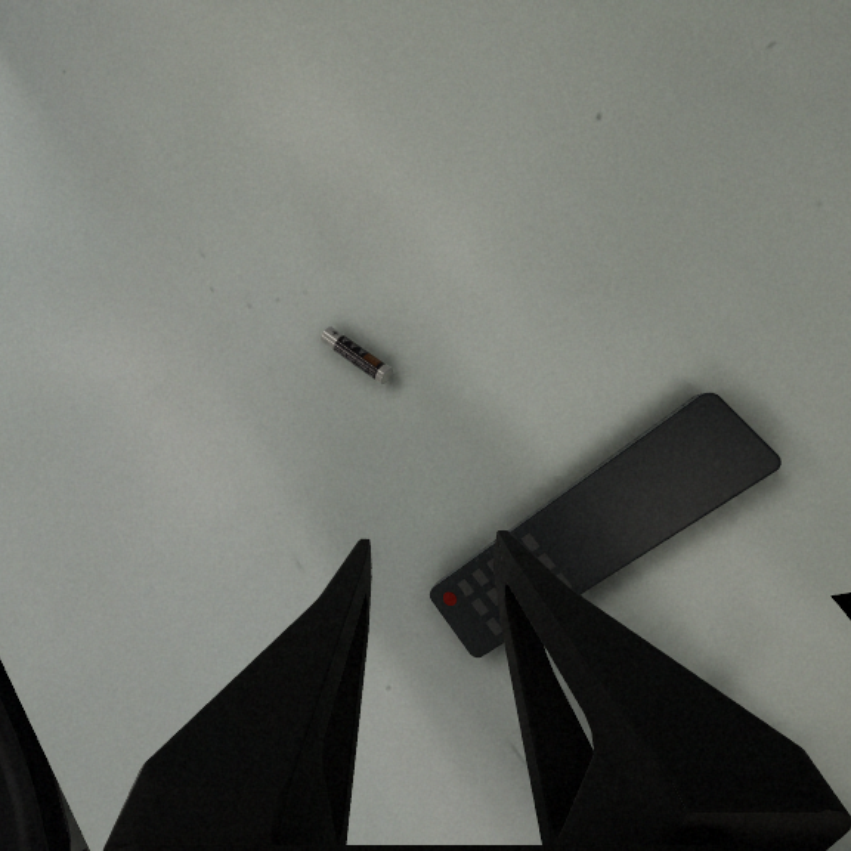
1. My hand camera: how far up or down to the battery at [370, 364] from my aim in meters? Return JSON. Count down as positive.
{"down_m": -0.016}
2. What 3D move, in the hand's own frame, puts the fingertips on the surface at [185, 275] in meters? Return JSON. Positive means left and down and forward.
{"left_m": 0.150, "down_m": -0.047, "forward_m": 0.193}
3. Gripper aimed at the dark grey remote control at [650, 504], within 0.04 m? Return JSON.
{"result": false}
